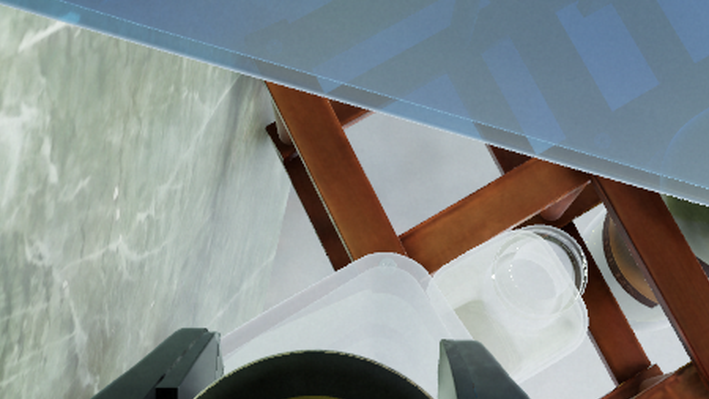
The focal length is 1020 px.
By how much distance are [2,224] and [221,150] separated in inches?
8.34

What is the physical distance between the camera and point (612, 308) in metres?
0.52

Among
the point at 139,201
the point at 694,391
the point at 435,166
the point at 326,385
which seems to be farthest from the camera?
the point at 435,166

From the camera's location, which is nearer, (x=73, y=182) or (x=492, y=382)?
(x=492, y=382)

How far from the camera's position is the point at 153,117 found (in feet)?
1.09

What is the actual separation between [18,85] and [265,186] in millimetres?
367

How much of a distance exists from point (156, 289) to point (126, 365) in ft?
0.10

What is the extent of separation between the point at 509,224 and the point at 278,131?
15.8 centimetres

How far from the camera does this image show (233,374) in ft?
0.28

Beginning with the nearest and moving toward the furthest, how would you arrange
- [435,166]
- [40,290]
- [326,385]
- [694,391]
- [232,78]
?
1. [326,385]
2. [40,290]
3. [694,391]
4. [232,78]
5. [435,166]

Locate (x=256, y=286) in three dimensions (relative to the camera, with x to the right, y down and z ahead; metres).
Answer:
(-0.065, 0.057, 0.669)

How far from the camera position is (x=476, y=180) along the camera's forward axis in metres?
0.68

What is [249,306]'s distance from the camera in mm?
667

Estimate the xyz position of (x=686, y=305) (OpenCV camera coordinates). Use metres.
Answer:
(0.131, 0.042, 0.399)

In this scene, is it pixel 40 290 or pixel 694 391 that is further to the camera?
pixel 694 391

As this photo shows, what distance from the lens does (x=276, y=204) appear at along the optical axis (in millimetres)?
654

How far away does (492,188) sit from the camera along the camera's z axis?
42.0cm

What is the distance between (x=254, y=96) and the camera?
1.594ft

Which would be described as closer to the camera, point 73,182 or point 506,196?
point 73,182

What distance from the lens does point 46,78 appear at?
24.0 cm

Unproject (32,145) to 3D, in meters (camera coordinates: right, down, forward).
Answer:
(-0.077, -0.013, 0.244)

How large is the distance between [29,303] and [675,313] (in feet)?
0.81

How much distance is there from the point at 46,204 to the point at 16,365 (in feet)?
0.15
